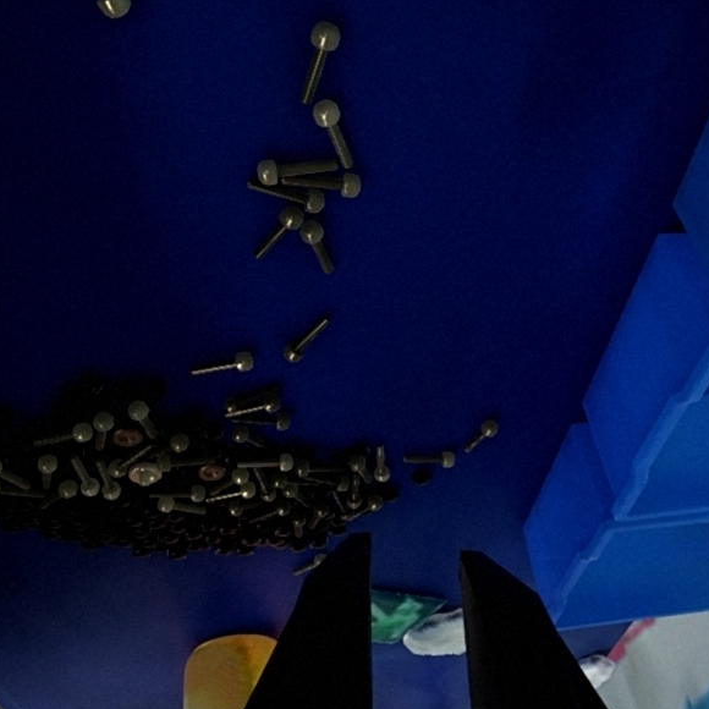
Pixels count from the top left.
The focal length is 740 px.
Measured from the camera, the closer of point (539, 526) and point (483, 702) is point (483, 702).
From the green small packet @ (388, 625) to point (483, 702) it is 337 mm.
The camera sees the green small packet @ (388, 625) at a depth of 417 mm.
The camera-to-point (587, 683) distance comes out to 90 mm.
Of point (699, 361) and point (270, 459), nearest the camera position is point (699, 361).
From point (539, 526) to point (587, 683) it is 257 mm.
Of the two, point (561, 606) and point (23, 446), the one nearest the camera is point (23, 446).
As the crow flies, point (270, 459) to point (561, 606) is 139 mm.
